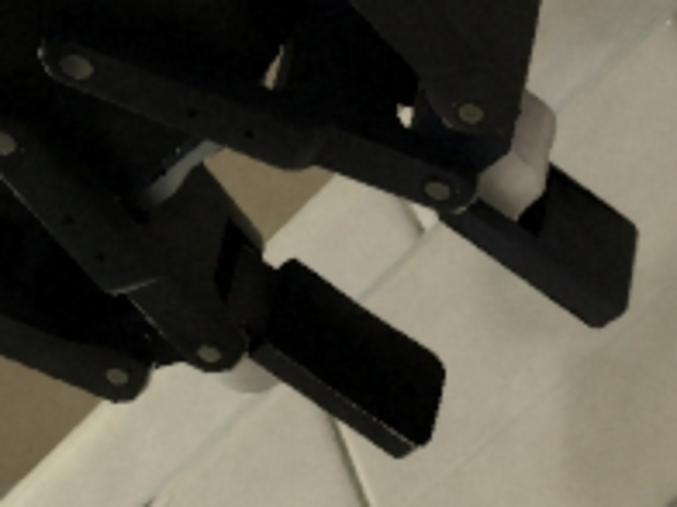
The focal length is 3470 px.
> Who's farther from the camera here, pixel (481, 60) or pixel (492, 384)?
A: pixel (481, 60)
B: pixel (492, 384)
B: pixel (492, 384)
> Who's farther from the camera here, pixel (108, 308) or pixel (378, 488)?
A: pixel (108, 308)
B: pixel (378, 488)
B: pixel (378, 488)
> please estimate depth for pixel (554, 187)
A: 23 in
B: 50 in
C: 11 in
A: 23 in
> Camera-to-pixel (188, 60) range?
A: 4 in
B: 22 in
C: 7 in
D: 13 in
B: 22 in
